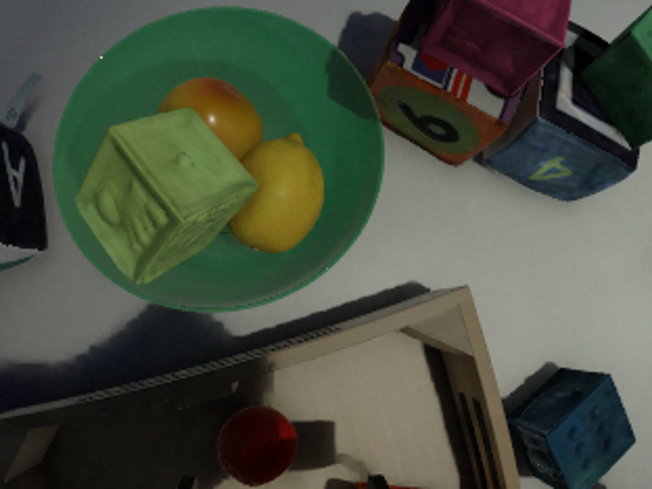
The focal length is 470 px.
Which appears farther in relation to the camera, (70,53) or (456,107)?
(70,53)

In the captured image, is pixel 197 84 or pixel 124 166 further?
pixel 197 84

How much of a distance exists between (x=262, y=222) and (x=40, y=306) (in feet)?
0.52

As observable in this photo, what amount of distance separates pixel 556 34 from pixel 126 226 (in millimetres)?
207

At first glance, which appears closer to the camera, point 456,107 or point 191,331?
point 456,107

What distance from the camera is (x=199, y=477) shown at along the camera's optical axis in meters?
0.25

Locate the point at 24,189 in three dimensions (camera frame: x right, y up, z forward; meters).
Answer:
(-0.179, 0.032, 0.237)

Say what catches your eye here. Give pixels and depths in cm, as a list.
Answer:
- green block (632, 78): 20.1 cm
- patterned toy block (1, 203): 20.6 cm
- teal block (567, 450): 22.9 cm
- yellow-green block (161, 216): 17.8 cm
- pink block (483, 32): 19.0 cm
- yellow fruit (287, 166): 22.7 cm

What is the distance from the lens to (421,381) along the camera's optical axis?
274mm

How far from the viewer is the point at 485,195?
0.30 meters

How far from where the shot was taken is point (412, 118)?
26.7 centimetres

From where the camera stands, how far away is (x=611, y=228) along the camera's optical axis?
30.8 centimetres

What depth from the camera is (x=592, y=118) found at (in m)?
0.23

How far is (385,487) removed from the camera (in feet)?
0.57

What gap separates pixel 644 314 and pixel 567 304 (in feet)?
0.26

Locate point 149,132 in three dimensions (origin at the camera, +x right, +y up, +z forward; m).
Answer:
(-0.077, 0.049, 0.190)

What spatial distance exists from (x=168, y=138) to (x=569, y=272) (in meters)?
0.27

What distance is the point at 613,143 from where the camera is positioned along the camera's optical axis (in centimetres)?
22.8
